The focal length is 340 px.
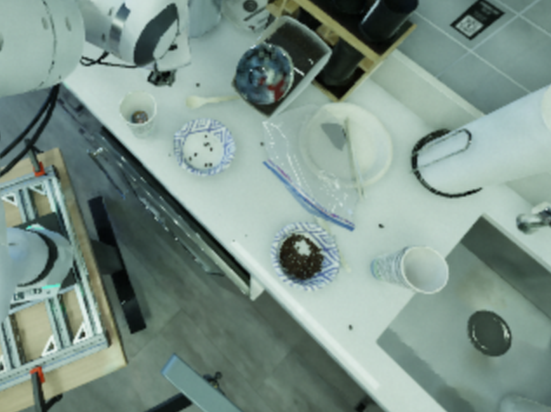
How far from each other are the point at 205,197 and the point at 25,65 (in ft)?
2.001

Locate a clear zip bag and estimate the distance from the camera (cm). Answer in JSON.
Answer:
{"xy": [325, 181], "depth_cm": 87.7}

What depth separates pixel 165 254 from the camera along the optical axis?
5.206ft

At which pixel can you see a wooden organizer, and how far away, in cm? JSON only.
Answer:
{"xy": [312, 4], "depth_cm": 78.6}

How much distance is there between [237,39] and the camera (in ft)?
3.076

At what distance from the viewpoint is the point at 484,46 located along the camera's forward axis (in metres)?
0.821

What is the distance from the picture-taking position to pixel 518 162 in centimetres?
75.8

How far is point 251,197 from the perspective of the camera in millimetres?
866

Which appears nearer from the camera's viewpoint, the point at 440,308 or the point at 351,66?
the point at 351,66

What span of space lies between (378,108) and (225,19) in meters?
0.477

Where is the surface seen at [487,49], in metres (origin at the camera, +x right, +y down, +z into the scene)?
(0.380, -0.319, 0.824)

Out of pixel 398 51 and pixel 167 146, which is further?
pixel 398 51

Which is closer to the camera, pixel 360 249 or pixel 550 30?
pixel 550 30

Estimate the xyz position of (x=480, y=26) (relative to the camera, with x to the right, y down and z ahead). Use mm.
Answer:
(358, -353, 793)

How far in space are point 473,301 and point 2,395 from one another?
1.239 meters

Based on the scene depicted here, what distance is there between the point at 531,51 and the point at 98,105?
900 mm

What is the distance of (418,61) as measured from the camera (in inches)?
36.49

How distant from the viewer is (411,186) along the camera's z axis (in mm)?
987

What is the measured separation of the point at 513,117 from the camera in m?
0.732

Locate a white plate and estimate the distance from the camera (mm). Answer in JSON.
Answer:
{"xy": [371, 145], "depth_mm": 979}
